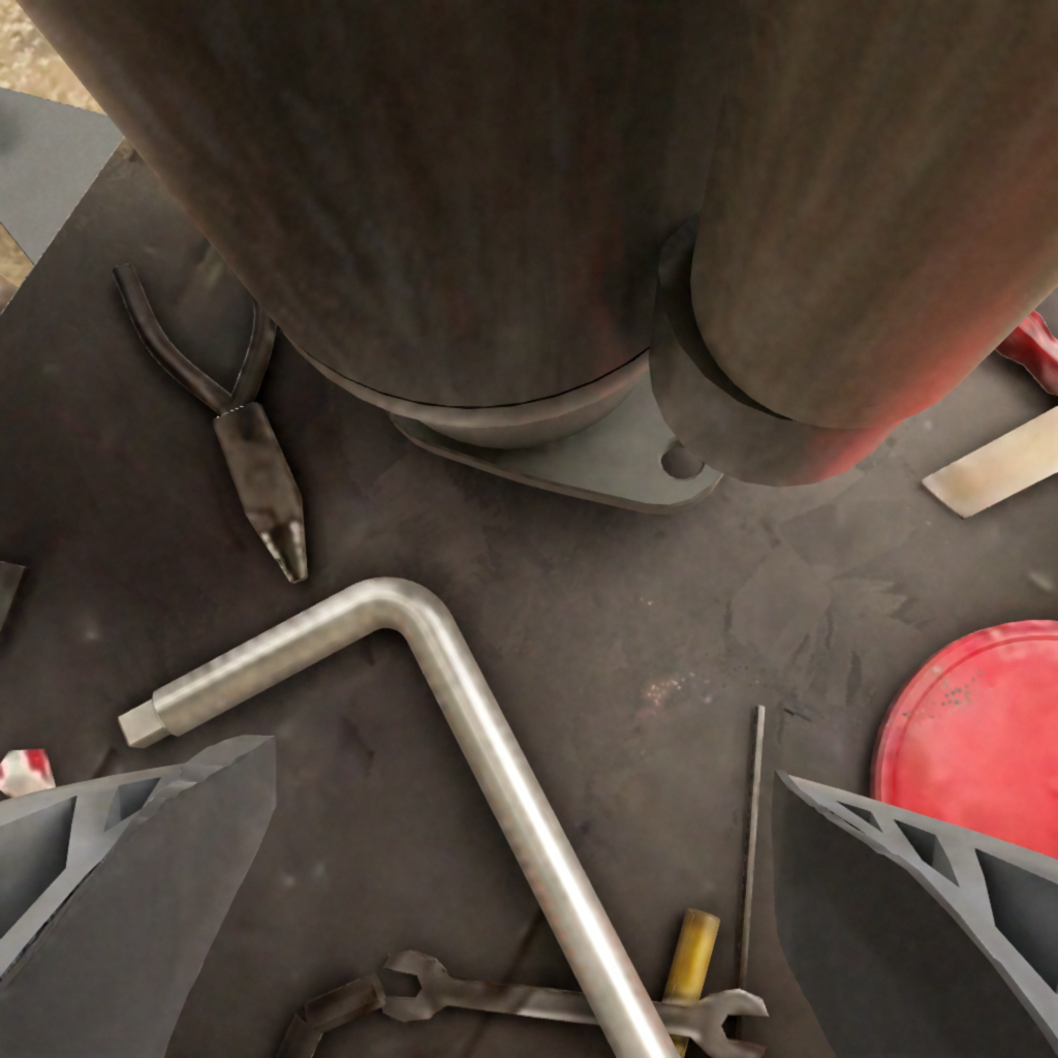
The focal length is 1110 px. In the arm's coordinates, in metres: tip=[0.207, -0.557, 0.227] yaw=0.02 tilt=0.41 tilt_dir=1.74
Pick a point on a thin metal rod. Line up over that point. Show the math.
Thin metal rod: pixel (744, 947)
Spot straight below the gripper: (563, 765)
Gap right in the image: about 0.058 m
Gap up in the image: about -0.054 m
Image right, in the arm's axes = (cos(yaw), sin(yaw)) = (cos(0.02), sin(0.02)) = (1.000, 0.020)
Image up, in the arm's axes = (-sin(yaw), cos(yaw)) = (-0.020, 1.000)
Move = gap right * image right + gap up * image up = 0.058 * (1.000, 0.020) + (-0.054) * (-0.020, 1.000) = (0.059, -0.053) m
Target = tip + move = (0.207, -0.557) + (0.059, -0.053) = (0.266, -0.610) m
Length of the move = sqrt(0.059^2 + (-0.053)^2) = 0.079 m
Lined up before the move (within 0.02 m)? 0.079 >= 0.02, so no
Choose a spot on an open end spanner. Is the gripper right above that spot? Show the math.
Open end spanner: pixel (445, 992)
Spot straight below the gripper: (563, 765)
Gap right in the image: about -0.035 m
Gap up in the image: about -0.071 m
Image right, in the arm's axes = (cos(yaw), sin(yaw)) = (cos(0.02), sin(0.02)) = (1.000, 0.020)
Image up, in the arm's axes = (-sin(yaw), cos(yaw)) = (-0.020, 1.000)
Move = gap right * image right + gap up * image up = -0.035 * (1.000, 0.020) + (-0.071) * (-0.020, 1.000) = (-0.034, -0.072) m
Target = tip + move = (0.207, -0.557) + (-0.034, -0.072) = (0.173, -0.629) m
Length of the move = sqrt((-0.034)^2 + (-0.072)^2) = 0.080 m
Lined up (within 0.02 m)? 0.080 >= 0.02, so no
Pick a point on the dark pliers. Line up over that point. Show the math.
Dark pliers: pixel (258, 483)
Spot straight below the gripper: (563, 765)
Gap right in the image: about -0.106 m
Gap up in the image: about 0.091 m
Image right, in the arm's axes = (cos(yaw), sin(yaw)) = (cos(0.02), sin(0.02)) = (1.000, 0.020)
Image up, in the arm's axes = (-sin(yaw), cos(yaw)) = (-0.020, 1.000)
Move = gap right * image right + gap up * image up = -0.106 * (1.000, 0.020) + 0.091 * (-0.020, 1.000) = (-0.108, 0.089) m
Target = tip + move = (0.207, -0.557) + (-0.108, 0.089) = (0.099, -0.468) m
Length of the move = sqrt((-0.108)^2 + 0.089^2) = 0.140 m
Lined up before the move (within 0.02 m)? 0.140 >= 0.02, so no
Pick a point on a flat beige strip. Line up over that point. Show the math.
Flat beige strip: pixel (1010, 464)
Spot straight below the gripper: (563, 765)
Gap right in the image: about 0.146 m
Gap up in the image: about 0.103 m
Image right, in the arm's axes = (cos(yaw), sin(yaw)) = (cos(0.02), sin(0.02)) = (1.000, 0.020)
Image up, in the arm's axes = (-sin(yaw), cos(yaw)) = (-0.020, 1.000)
Move = gap right * image right + gap up * image up = 0.146 * (1.000, 0.020) + 0.103 * (-0.020, 1.000) = (0.144, 0.106) m
Target = tip + move = (0.207, -0.557) + (0.144, 0.106) = (0.351, -0.451) m
Length of the move = sqrt(0.144^2 + 0.106^2) = 0.179 m
Lined up before the move (within 0.02 m)? 0.179 >= 0.02, so no
